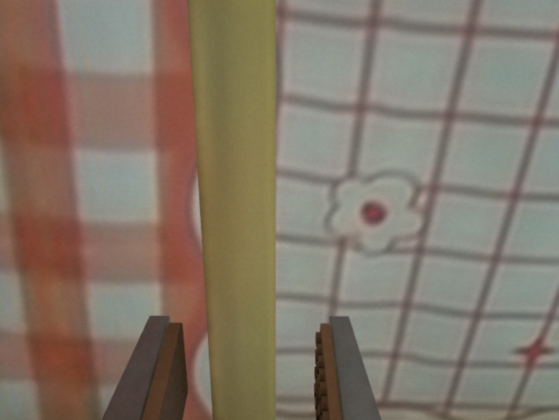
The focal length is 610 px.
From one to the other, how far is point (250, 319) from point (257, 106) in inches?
1.60

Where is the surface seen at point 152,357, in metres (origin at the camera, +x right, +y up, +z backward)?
(-0.026, -0.030, -0.123)

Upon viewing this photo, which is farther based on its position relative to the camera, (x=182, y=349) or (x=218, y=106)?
(x=182, y=349)

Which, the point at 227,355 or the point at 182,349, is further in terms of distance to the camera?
the point at 182,349

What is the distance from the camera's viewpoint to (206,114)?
9.5cm

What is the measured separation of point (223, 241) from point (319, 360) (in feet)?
0.124

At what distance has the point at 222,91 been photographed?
9.3cm

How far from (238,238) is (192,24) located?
3.6 cm

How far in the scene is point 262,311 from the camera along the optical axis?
0.112 meters

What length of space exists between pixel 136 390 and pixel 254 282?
0.031 m

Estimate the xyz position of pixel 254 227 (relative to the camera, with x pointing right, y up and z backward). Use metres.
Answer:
(-0.004, -0.003, -0.104)

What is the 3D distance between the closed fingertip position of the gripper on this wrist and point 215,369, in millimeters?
22

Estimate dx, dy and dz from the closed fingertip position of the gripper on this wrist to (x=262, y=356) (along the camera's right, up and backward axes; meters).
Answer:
(0.004, 0.006, 0.023)

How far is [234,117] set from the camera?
0.095 metres

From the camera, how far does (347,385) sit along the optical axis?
11.6cm

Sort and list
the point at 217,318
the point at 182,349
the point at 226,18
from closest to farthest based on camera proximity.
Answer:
1. the point at 226,18
2. the point at 217,318
3. the point at 182,349

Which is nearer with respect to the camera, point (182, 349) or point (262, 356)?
point (262, 356)

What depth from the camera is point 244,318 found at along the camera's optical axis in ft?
0.369

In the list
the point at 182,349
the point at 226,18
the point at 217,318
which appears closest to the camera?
the point at 226,18

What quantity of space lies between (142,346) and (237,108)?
5.8cm

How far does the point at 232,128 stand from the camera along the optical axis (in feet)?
0.315

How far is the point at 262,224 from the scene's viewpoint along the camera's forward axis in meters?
0.104

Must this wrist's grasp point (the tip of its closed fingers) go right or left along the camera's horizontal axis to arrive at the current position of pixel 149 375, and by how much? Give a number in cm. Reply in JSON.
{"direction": "left", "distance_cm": 1.8}

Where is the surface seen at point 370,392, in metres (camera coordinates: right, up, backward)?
(0.017, -0.034, -0.114)

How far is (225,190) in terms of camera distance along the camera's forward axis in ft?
0.331
